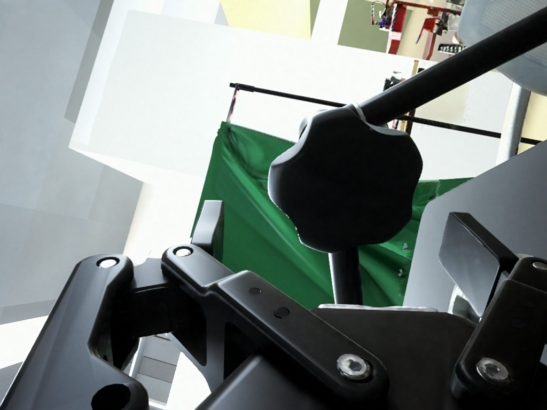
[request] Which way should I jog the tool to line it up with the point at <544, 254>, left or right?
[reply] right
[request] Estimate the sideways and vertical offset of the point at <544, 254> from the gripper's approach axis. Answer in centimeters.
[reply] right: 24.6 centimeters; down: 13.4 centimeters
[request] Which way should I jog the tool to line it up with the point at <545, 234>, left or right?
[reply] right
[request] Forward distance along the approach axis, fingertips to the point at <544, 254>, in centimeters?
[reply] ~18.8 centimeters
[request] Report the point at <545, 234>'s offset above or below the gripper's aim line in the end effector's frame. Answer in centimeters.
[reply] down: 11.8 centimeters
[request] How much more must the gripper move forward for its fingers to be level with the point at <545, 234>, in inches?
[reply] ~8.0 inches
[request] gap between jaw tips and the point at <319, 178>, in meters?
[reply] ~0.024 meters
